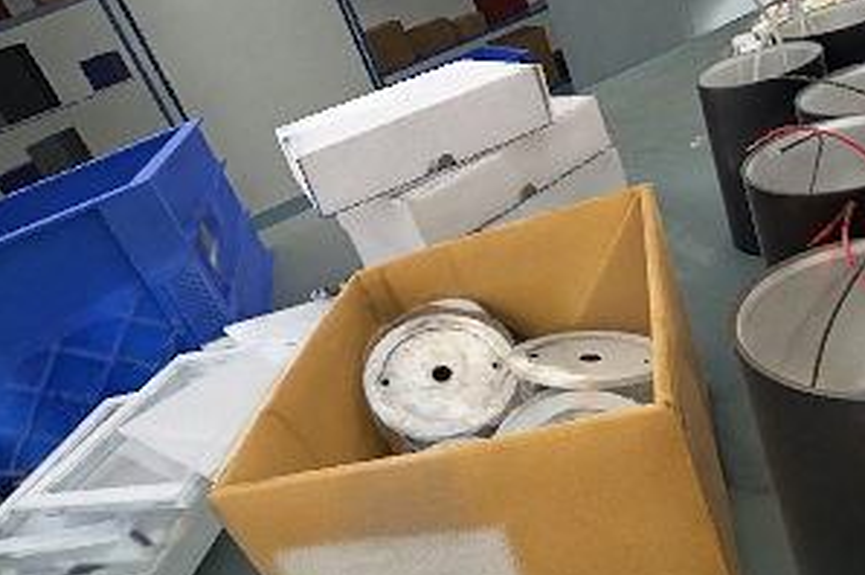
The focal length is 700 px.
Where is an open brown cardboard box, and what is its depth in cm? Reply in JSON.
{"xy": [552, 521], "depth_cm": 26.6}
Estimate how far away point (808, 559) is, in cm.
26.3
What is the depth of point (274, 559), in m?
0.30
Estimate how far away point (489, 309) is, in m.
0.45
